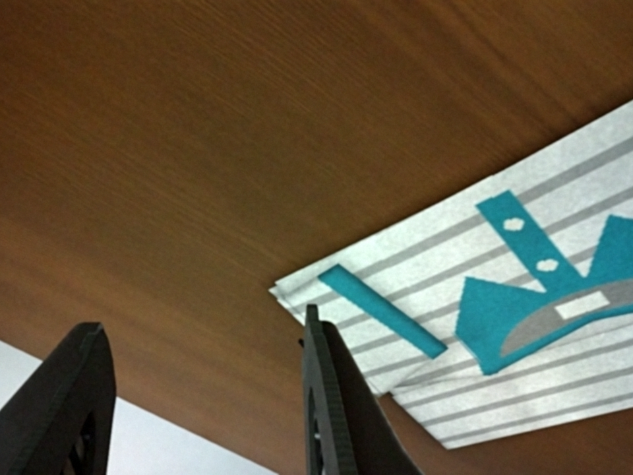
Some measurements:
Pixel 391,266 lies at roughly 337 millimeters from the camera.
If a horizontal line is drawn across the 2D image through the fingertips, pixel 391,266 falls above it.
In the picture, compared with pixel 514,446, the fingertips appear higher.
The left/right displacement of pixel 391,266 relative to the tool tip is 87 millimeters right.
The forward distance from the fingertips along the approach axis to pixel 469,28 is 188 millimeters.
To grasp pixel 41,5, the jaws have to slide left.
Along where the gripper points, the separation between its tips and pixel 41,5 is 223 millimeters.
